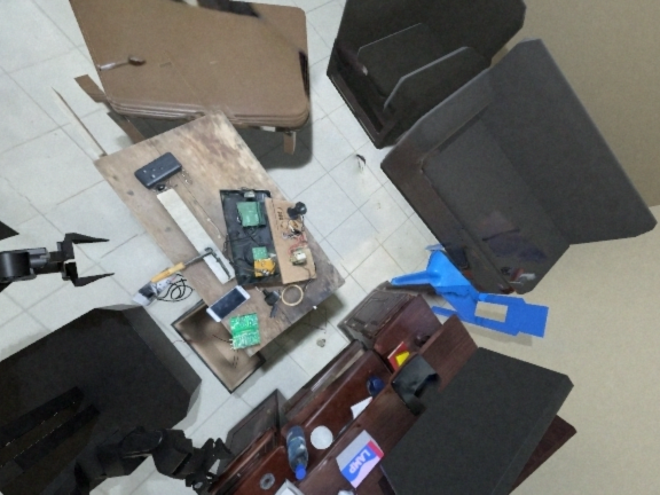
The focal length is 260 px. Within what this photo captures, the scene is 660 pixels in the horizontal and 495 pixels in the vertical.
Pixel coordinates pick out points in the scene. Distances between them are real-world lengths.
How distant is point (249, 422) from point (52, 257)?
1.105 m

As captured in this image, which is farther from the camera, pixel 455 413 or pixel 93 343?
pixel 93 343

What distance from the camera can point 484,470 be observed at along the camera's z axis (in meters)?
0.561

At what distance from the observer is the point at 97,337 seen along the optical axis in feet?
4.208

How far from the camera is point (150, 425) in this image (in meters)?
1.274

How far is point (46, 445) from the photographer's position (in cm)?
100.4

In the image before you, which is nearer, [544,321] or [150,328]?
[544,321]

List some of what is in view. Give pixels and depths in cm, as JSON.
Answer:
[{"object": "lamp box", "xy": [361, 452], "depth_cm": 83.8}, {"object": "blue plastic chair", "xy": [447, 276], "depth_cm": 142.9}, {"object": "dark rectangular box", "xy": [154, 172], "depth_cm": 110.7}, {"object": "flat tan board", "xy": [288, 212], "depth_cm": 118.3}]

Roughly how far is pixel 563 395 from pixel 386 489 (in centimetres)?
64.7

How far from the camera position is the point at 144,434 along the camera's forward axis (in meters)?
0.878

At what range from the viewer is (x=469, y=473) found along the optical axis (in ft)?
1.900

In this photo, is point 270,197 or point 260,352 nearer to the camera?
point 270,197

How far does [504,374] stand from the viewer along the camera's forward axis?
72.8 centimetres

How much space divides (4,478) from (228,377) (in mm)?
662

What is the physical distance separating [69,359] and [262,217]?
958 millimetres

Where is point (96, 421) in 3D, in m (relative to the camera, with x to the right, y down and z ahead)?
(-0.901, 0.703, 1.248)

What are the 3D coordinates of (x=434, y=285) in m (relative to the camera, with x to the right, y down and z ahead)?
(0.628, 0.221, 1.422)

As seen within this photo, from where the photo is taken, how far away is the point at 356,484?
0.825m
